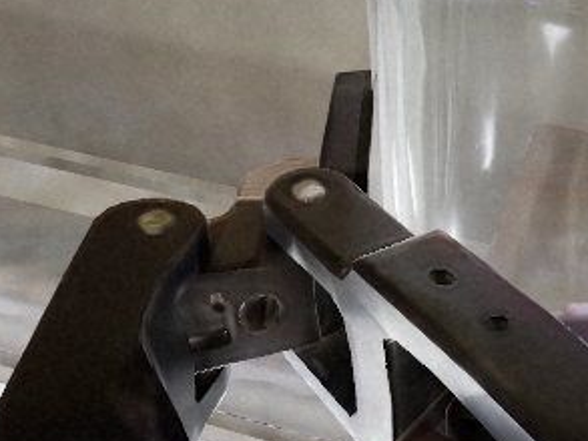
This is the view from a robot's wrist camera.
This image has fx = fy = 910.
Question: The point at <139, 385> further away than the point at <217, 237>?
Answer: No

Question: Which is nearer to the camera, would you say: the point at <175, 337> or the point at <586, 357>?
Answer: The point at <586, 357>

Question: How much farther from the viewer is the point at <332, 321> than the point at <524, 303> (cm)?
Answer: 3.6 centimetres

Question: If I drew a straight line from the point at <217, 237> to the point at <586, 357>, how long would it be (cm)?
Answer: 5.6 centimetres

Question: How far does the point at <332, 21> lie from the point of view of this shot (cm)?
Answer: 85.4 centimetres

